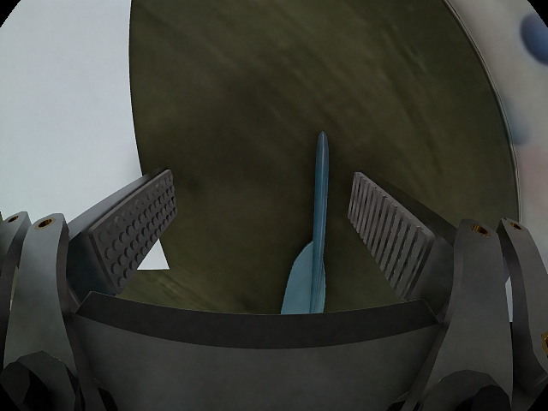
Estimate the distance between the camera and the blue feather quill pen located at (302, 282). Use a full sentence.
Relative to the camera, the blue feather quill pen located at (302, 282) sits at a depth of 146 mm.

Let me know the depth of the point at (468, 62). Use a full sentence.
Along the camera's viewing axis, the point at (468, 62) is 102 mm out.

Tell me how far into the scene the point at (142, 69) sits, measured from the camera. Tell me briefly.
The point at (142, 69) is at a depth of 95 mm.

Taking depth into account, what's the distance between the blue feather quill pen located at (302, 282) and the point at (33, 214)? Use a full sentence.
A straight line from the blue feather quill pen located at (302, 282) to the point at (33, 214) would be 232 mm long.

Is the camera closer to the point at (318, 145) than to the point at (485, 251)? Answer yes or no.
No

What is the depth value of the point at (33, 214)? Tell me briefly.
The depth of the point at (33, 214) is 113 mm.

